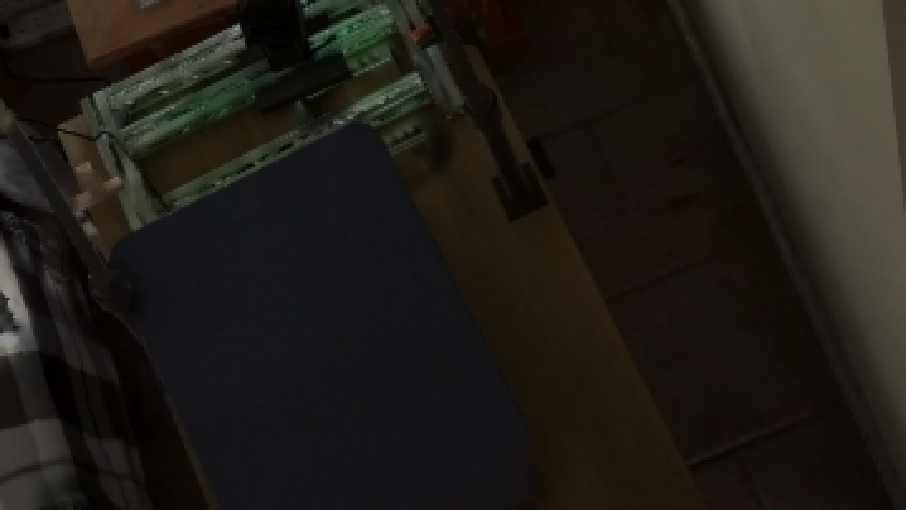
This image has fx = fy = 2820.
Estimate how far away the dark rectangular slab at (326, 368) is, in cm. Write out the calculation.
True size ~ 39.0 cm
Opposite edges: (186, 439), (464, 300)
Size in the image = sqrt((464 - 186)**2 + (439 - 300)**2) = 311 px
Distance from the camera = focal length * true size / size in the image = 2820 * 39.0 / 311 = 353.6 cm
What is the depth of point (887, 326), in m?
3.525
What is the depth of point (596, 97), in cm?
477.7
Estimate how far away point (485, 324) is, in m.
3.843
